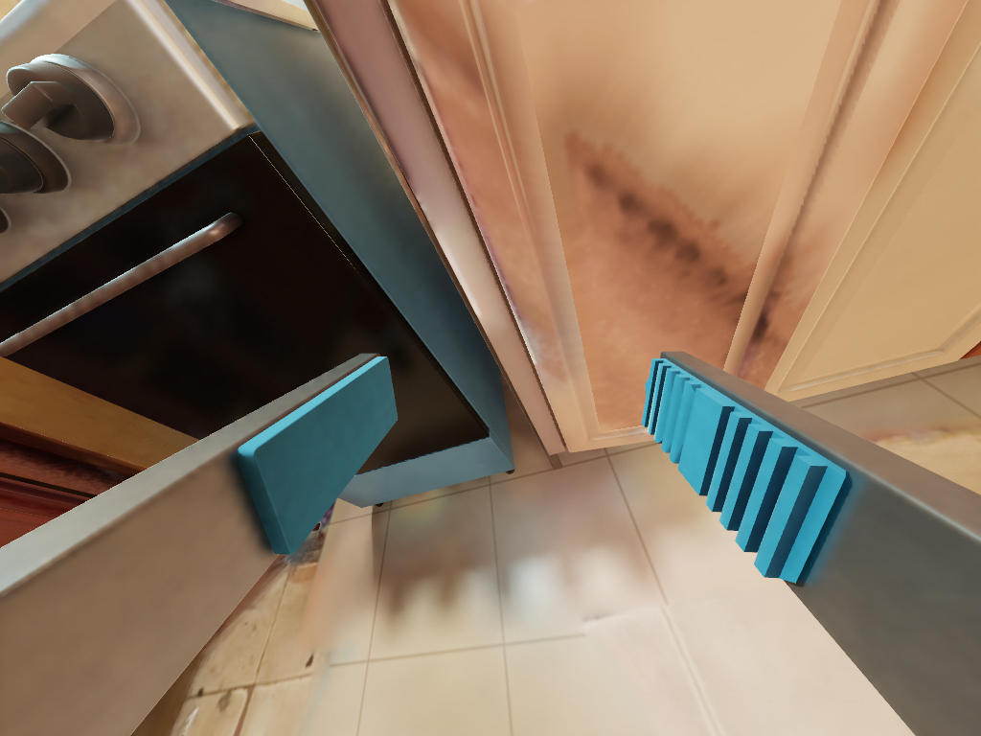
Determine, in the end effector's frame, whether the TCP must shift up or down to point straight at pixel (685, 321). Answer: down
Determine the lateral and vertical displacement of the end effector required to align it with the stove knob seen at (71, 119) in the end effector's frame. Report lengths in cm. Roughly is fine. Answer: left by 33; up by 14
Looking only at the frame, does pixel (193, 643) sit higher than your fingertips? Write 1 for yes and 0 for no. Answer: 0
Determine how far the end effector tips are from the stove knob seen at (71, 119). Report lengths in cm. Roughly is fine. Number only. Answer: 39
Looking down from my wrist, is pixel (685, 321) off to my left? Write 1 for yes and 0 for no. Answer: 0
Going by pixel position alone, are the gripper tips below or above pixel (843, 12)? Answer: below
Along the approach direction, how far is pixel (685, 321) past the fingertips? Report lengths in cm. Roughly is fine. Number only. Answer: 32
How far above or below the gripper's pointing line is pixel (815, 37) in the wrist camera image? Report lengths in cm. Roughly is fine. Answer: up by 18
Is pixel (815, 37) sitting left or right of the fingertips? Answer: right
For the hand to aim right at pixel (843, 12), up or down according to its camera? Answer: up
